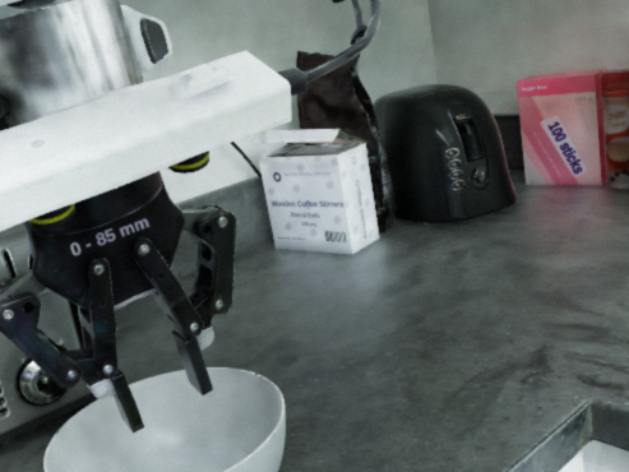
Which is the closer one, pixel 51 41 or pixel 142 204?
pixel 51 41

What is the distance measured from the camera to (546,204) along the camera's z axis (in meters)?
1.101

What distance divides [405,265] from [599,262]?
228mm

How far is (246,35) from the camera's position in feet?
3.659

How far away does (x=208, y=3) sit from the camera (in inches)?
41.92

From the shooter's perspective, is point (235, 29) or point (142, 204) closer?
point (142, 204)

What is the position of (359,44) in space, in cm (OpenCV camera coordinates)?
(2.2, -9.6, 37.1)

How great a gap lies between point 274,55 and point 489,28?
40.3 cm

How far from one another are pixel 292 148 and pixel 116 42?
2.469ft

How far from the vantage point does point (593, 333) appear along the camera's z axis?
694 mm

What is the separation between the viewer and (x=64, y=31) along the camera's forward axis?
31.5 centimetres

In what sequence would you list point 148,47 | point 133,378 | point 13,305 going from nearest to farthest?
point 13,305
point 148,47
point 133,378

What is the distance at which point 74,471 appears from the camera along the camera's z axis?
1.764ft

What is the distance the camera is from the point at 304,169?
1.030 metres

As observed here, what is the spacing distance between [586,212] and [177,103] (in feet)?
2.798

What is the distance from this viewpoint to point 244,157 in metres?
1.090

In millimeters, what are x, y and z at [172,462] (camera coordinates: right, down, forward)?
(-112, 179, 586)
